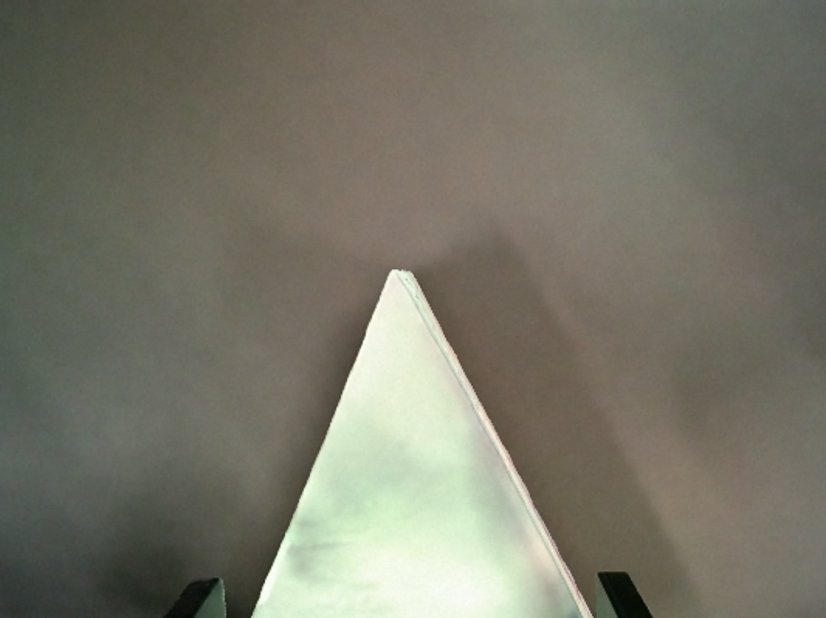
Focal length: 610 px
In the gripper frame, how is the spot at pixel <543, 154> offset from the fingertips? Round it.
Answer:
In the end effector's own frame, reaching the spot at pixel <543, 154> takes a move of 4 cm to the right, 12 cm up and 6 cm forward.
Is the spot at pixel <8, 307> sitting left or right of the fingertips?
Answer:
Left, as far as I can tell.
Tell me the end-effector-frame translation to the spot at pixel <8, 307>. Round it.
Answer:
Using the gripper's own axes, the move from the fingertips to the spot at pixel <8, 307> is 15 cm to the left, 7 cm up and 6 cm forward.
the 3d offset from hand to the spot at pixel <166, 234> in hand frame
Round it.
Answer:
That's 9 cm to the left, 9 cm up and 6 cm forward.
